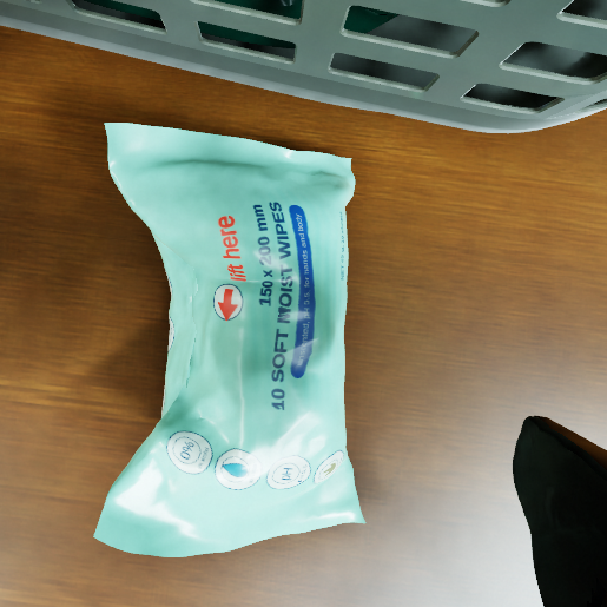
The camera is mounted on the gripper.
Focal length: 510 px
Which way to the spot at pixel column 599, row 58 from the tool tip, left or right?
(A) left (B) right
(B) right
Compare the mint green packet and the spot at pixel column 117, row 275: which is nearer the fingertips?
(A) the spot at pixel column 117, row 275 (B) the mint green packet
(B) the mint green packet
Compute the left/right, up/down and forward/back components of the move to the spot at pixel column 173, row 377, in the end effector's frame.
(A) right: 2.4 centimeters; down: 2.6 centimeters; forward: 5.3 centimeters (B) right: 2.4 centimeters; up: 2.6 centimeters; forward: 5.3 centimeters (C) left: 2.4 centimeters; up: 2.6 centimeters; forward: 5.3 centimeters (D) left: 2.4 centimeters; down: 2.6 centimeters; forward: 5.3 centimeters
(D) left: 2.4 centimeters; down: 2.6 centimeters; forward: 5.3 centimeters
